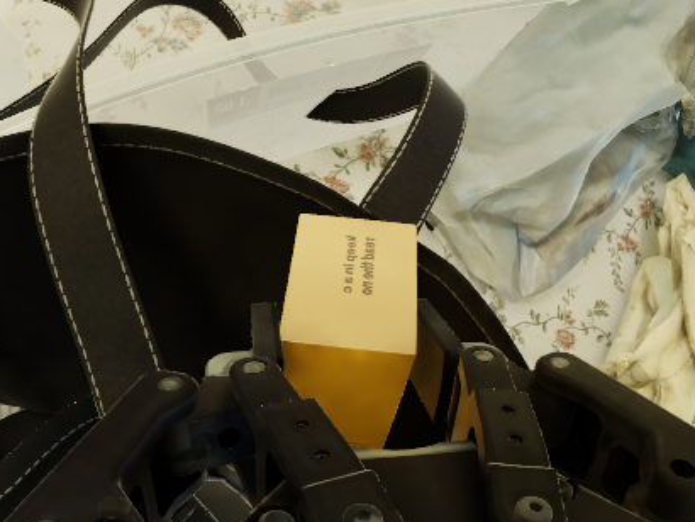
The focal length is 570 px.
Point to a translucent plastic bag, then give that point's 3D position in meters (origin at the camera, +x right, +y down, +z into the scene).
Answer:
[560,134], at (0.157, -0.093, 0.390)

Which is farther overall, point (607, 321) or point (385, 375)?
point (607, 321)

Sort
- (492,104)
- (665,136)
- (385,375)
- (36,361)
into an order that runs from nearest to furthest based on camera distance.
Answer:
1. (385,375)
2. (36,361)
3. (492,104)
4. (665,136)

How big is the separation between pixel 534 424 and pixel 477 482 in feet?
0.05

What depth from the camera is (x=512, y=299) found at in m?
0.54

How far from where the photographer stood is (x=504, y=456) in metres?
0.09

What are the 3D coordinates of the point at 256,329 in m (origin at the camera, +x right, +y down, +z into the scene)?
(-0.024, 0.018, 0.147)

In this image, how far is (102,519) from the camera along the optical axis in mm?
73

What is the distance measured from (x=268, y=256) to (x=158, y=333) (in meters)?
0.12

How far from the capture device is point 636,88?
361mm

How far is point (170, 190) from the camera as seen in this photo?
230mm

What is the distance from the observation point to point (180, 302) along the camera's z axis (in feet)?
1.02

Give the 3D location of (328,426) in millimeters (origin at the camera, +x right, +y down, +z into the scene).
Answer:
(-3, 29, 96)

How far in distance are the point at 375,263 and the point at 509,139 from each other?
28.0cm

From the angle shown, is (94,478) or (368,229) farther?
(368,229)

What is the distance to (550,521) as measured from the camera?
0.07 m

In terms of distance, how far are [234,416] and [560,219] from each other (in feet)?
1.34

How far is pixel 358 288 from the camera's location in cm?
16.0
